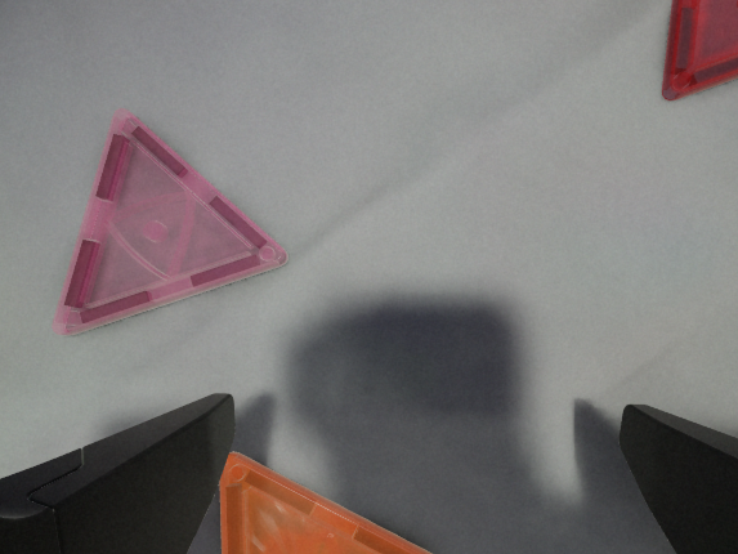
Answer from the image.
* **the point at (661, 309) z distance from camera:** 14.0 cm
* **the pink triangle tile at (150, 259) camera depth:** 14.6 cm
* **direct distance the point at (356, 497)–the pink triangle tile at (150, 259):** 9.2 cm
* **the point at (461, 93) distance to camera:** 15.4 cm
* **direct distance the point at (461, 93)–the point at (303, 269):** 7.5 cm
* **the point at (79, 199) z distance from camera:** 15.6 cm
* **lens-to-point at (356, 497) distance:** 13.7 cm
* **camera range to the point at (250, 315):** 14.7 cm
